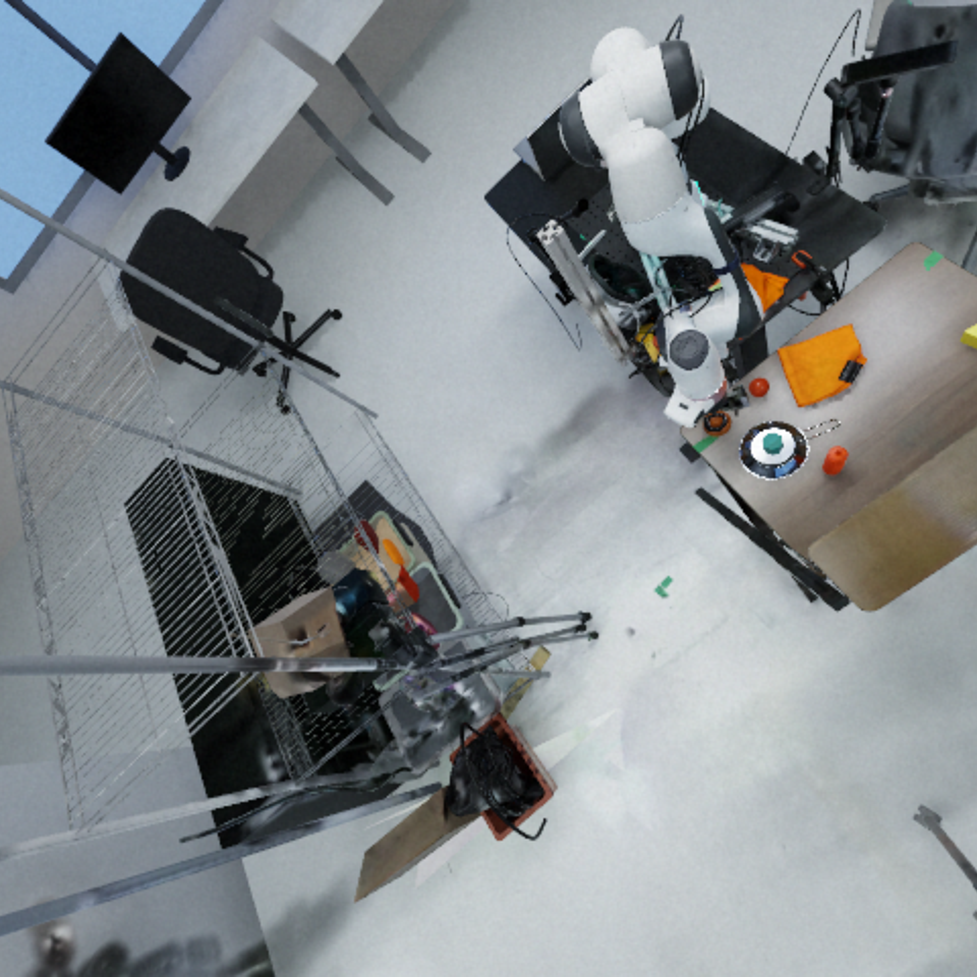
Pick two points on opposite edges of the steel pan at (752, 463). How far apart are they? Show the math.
Actual size ≈ 12.8 cm
Edges: (762, 478), (784, 423)
Apparent size = sqrt((784 - 762)^2 + (478 - 423)^2) = 59 px
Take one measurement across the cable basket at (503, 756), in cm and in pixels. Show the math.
Actual size ≈ 35.7 cm
Edges: (450, 759), (553, 796)
Apparent size = sqrt((553 - 450)^2 + (796 - 759)^2) = 109 px
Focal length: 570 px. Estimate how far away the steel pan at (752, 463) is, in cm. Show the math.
Distance = focal length * actual size / apparent size = 570 * 12.8 / 59 = 123.7 cm
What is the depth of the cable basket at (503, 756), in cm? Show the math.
Distance = focal length * actual size / apparent size = 570 * 35.7 / 109 = 186.7 cm
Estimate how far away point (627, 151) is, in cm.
85.7
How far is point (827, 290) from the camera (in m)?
1.33
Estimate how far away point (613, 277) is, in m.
1.54
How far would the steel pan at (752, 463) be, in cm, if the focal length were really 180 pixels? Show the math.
Distance = focal length * actual size / apparent size = 180 * 12.8 / 59 = 39.1 cm
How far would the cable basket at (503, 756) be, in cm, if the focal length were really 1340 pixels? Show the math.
Distance = focal length * actual size / apparent size = 1340 * 35.7 / 109 = 438.9 cm
